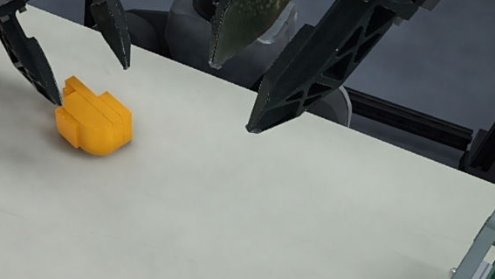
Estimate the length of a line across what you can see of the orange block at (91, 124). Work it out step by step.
Actual size ≈ 4.8 cm
Endpoints: (81, 146), (107, 91)
Size in the image = √((107 - 81)² + (146 - 91)²) = 61 px
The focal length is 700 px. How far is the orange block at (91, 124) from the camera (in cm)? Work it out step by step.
Depth = focal length · actual size / size in the image = 700 · 4.8 / 61 = 55.1 cm
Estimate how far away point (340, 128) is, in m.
0.60
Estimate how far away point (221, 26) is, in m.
0.31
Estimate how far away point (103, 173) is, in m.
0.54
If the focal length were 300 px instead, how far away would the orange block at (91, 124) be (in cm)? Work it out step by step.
Depth = focal length · actual size / size in the image = 300 · 4.8 / 61 = 23.6 cm
